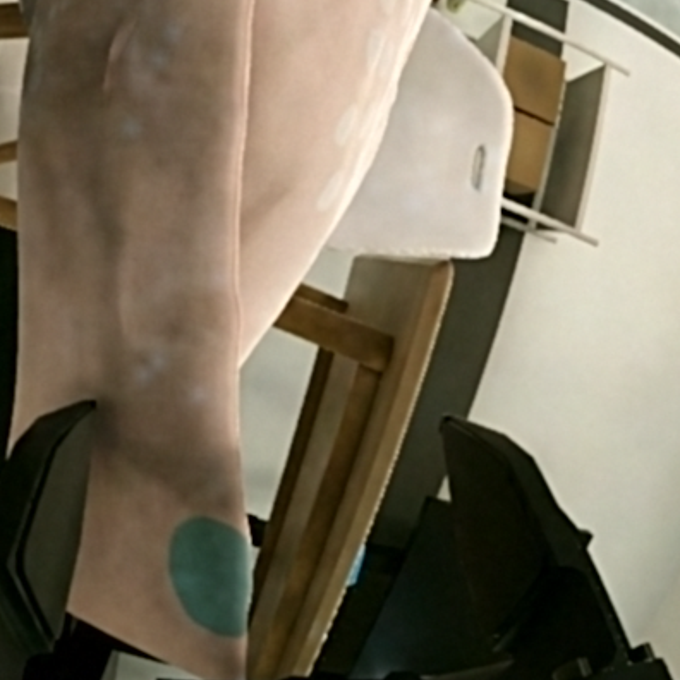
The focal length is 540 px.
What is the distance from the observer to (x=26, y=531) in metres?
0.065

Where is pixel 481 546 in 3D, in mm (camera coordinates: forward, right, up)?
(101, 30, -40)

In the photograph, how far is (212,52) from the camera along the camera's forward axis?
0.343ft

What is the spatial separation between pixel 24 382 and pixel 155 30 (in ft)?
0.318

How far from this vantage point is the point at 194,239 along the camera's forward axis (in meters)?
0.109

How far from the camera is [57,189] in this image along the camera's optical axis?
10.9 cm

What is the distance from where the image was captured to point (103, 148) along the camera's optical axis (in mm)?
105

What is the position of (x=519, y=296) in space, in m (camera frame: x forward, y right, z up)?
(1.830, 0.632, 0.160)

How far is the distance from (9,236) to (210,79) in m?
1.035

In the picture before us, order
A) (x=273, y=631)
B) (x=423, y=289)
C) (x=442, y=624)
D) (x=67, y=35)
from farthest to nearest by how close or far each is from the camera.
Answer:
(x=442, y=624)
(x=273, y=631)
(x=423, y=289)
(x=67, y=35)

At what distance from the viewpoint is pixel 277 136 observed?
0.447 ft

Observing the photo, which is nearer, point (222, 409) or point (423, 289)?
point (222, 409)

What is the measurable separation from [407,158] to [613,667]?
0.653 m

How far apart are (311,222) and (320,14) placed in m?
0.066

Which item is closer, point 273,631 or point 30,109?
point 30,109

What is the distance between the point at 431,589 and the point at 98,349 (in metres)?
1.856

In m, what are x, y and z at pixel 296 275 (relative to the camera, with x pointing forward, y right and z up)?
(0.186, -0.015, 0.022)

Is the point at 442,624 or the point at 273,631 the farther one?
the point at 442,624

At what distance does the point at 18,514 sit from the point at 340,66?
0.133 m

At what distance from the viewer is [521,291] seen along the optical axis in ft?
5.995

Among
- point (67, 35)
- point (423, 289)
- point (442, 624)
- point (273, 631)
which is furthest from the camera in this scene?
point (442, 624)

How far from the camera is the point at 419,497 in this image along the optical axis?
6.338 ft

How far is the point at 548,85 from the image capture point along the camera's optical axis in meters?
1.498
